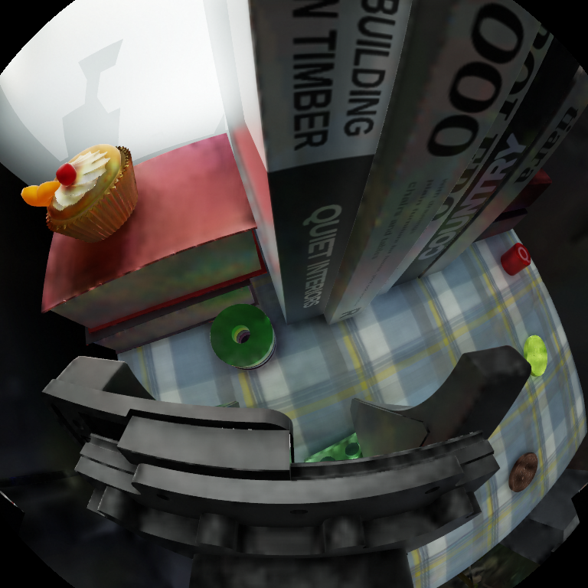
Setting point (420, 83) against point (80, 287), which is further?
point (80, 287)

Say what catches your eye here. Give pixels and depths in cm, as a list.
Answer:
- red book [200, 193]: 13.1 cm
- cupcake [102, 176]: 9.4 cm
- dark brown round cookie [520, 468]: 13.7 cm

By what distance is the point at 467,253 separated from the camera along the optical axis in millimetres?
230

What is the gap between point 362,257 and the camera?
0.331 feet

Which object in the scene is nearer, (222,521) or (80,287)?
(222,521)

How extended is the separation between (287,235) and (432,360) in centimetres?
17.8

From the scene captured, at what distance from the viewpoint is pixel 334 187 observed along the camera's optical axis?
7.1cm

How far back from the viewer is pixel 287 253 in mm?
99

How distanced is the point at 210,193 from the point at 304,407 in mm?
162

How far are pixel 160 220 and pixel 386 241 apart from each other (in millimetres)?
117

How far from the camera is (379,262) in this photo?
0.11m

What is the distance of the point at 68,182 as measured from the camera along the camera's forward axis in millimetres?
78

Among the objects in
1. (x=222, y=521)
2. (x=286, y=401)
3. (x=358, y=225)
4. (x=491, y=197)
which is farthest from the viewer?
(x=286, y=401)

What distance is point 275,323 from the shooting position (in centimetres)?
20.5

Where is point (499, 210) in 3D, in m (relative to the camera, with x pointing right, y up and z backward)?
(0.143, 0.058, -0.128)

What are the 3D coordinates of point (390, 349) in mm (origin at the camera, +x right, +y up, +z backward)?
(79, -45, -194)

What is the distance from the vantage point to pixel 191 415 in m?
0.04

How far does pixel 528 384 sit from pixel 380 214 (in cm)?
27.5
